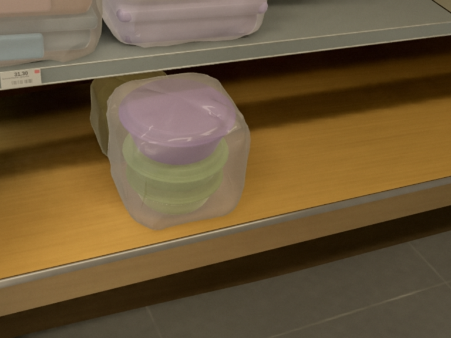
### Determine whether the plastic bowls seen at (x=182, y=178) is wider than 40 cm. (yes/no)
No.

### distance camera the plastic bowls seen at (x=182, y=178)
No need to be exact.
Around 97 cm.

